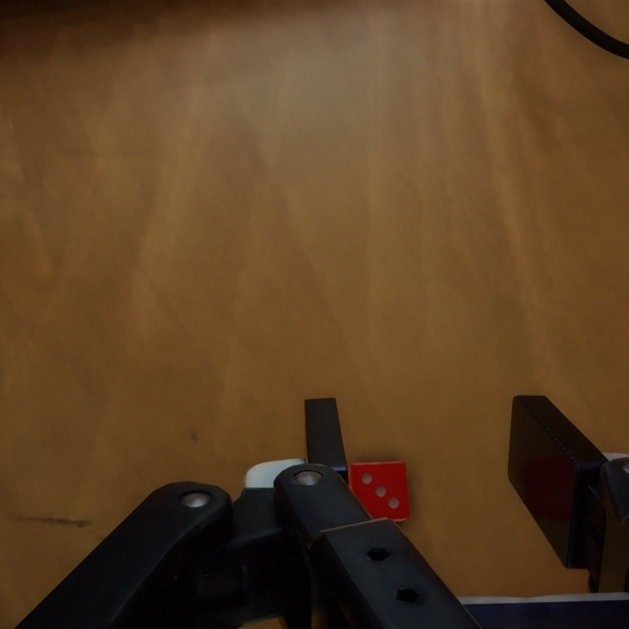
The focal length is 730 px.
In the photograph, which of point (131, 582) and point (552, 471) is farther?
point (552, 471)

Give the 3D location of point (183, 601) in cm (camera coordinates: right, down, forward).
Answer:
(-2.1, 4.5, 11.6)

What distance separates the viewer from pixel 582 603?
0.094 meters

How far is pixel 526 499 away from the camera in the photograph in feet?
0.521

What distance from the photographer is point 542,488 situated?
14.9 cm

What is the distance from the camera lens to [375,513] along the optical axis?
0.651 feet

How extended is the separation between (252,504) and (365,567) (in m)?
0.038

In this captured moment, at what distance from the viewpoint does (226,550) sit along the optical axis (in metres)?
0.113

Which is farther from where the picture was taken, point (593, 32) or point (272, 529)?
point (593, 32)

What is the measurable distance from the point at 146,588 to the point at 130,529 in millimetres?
14

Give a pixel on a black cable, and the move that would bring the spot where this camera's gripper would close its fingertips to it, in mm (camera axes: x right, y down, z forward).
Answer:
(586, 32), offset (64, -120, 67)

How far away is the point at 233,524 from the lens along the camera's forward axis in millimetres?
118

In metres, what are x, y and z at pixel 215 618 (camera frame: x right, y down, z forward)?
(-0.015, 0.048, 0.115)

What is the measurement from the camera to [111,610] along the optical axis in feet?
0.291

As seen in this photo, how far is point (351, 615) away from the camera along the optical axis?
86mm

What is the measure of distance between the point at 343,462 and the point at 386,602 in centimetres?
4.9

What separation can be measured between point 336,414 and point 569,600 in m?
0.067

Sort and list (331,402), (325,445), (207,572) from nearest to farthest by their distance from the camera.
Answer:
(207,572), (325,445), (331,402)
